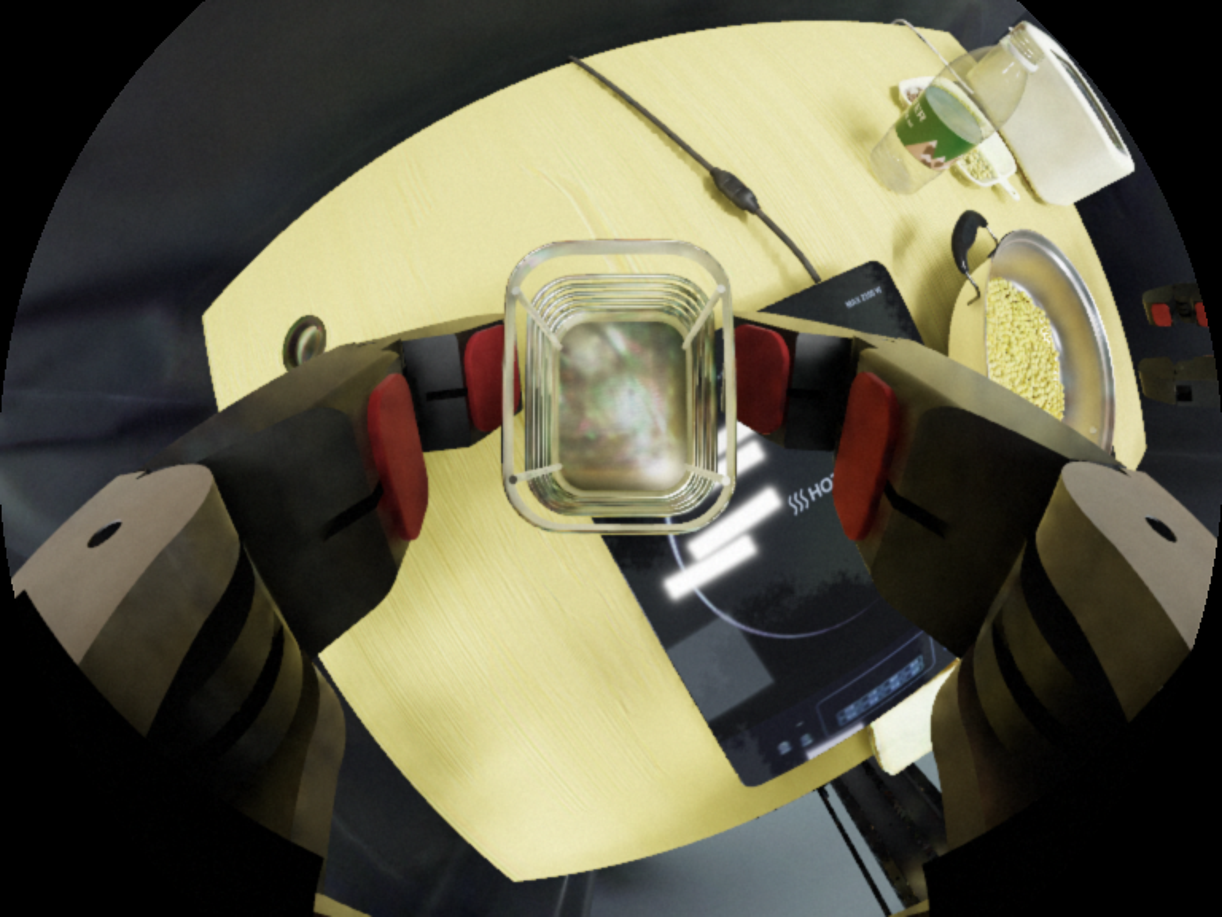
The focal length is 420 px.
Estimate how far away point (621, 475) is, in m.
0.222
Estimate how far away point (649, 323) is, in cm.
21.9
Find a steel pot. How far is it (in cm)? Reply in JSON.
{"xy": [1076, 351], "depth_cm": 25.4}
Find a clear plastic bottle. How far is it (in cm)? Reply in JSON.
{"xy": [907, 155], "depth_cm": 23.5}
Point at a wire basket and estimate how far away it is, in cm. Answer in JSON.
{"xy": [654, 408], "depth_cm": 22.0}
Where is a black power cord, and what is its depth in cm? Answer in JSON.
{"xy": [737, 188], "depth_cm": 26.8}
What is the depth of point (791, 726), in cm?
26.1
